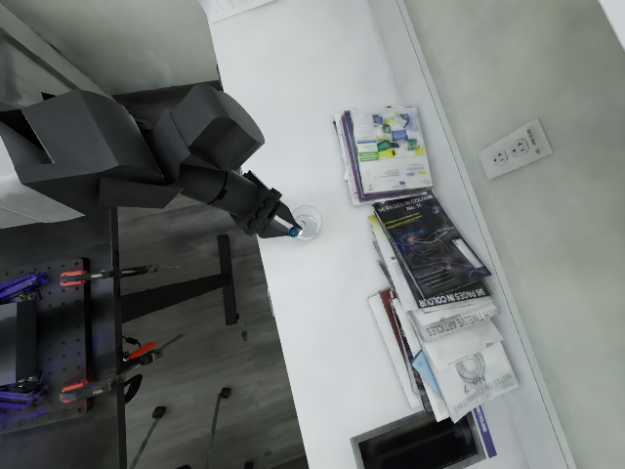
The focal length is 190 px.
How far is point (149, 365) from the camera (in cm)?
121.5
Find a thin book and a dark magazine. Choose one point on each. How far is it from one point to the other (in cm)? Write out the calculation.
Thin book: at (402, 147), depth ~ 56.1 cm
Dark magazine: at (429, 234), depth ~ 52.7 cm
Offset in the image plane ~ 27.2 cm
Depth offset = 56.1 - 52.7 = 3.4 cm
Straight-line distance = sqrt(offset in the image plane**2 + depth offset**2) = sqrt(27.2**2 + 3.4**2) = 27.4 cm
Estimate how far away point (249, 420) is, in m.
1.219
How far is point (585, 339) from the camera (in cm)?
36.5
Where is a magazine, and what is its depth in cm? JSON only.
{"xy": [429, 319], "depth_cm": 44.9}
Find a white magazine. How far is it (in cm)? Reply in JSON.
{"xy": [486, 310], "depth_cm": 46.5}
